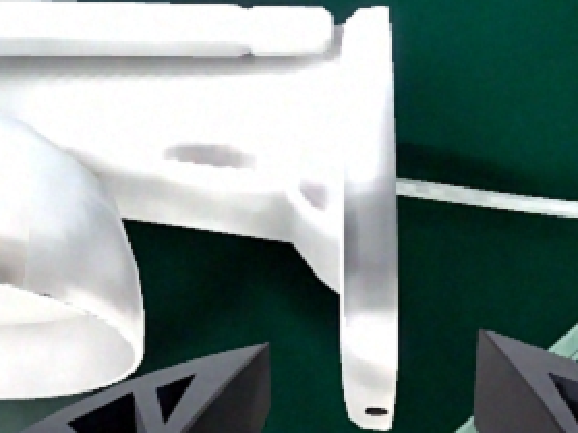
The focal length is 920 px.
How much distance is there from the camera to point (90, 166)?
0.20m

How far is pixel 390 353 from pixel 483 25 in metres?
0.12

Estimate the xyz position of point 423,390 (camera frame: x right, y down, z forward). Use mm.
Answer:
(34, 44, 230)

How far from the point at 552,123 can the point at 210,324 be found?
10.4cm

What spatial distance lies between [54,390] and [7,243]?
0.08 metres

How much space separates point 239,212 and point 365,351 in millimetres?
55

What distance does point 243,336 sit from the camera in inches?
9.29

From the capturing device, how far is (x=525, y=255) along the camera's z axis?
0.23 meters

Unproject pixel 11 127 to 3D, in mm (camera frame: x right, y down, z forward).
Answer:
(-55, -18, 187)

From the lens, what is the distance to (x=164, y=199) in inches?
8.01

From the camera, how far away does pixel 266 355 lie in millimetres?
135

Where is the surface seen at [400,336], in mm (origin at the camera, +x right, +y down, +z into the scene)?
(29, 31, 233)

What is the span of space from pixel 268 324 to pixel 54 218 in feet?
0.25

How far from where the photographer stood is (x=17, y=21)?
0.20 m

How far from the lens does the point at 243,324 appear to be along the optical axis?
23.7 cm

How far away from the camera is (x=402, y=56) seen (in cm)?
24.7

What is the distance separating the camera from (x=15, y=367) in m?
0.24
